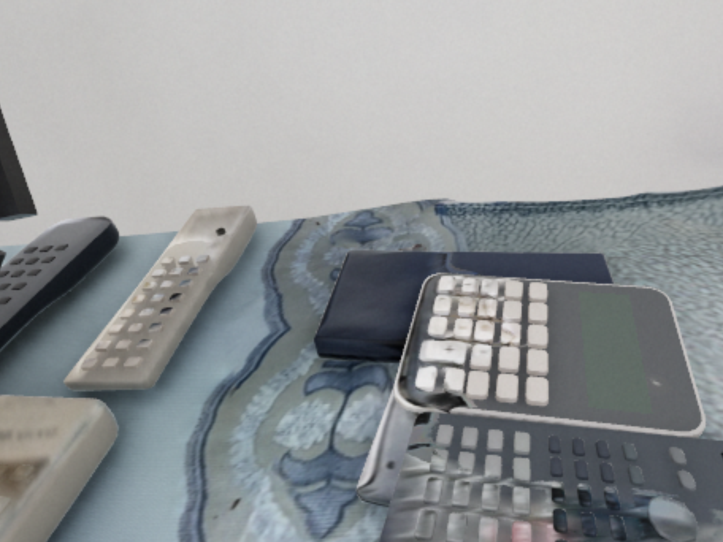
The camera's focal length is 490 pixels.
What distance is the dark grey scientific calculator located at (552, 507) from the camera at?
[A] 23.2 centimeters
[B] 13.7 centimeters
[B] 13.7 centimeters

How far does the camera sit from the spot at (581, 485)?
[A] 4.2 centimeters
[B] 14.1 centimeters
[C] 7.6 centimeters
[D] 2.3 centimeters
[B] 14.1 centimeters

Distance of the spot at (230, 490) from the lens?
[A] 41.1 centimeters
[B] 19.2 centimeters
[B] 19.2 centimeters

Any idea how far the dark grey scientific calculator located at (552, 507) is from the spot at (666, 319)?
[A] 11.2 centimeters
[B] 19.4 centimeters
[A] 11.2 centimeters

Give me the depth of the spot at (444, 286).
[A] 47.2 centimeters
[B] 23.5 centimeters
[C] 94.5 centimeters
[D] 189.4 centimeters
[B] 23.5 centimeters

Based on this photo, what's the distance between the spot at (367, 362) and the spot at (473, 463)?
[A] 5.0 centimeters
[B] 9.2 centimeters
[B] 9.2 centimeters

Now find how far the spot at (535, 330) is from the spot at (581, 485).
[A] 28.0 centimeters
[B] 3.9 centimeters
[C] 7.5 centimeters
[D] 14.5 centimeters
[C] 7.5 centimeters

